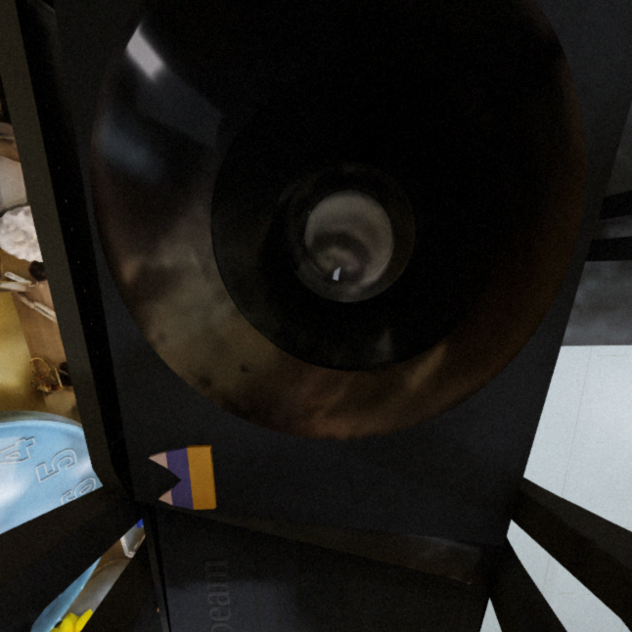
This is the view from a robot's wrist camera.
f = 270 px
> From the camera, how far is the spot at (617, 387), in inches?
~38.3 inches
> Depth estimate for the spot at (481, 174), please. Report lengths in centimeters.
~6.3 centimeters
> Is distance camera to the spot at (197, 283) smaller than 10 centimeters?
Yes
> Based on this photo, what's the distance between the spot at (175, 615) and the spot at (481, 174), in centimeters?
~14.0 centimeters
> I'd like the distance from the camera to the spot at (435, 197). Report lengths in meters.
~0.072 meters
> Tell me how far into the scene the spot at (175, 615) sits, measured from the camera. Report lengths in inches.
~2.8 inches
